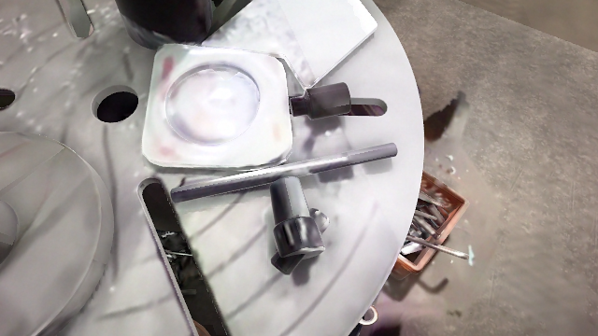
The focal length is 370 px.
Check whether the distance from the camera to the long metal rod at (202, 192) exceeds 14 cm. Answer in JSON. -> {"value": true}
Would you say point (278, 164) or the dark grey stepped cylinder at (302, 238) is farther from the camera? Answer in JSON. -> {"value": "point (278, 164)"}
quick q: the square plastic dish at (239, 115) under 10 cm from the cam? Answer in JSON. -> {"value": false}
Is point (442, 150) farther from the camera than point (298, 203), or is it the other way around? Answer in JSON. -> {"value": "point (442, 150)"}
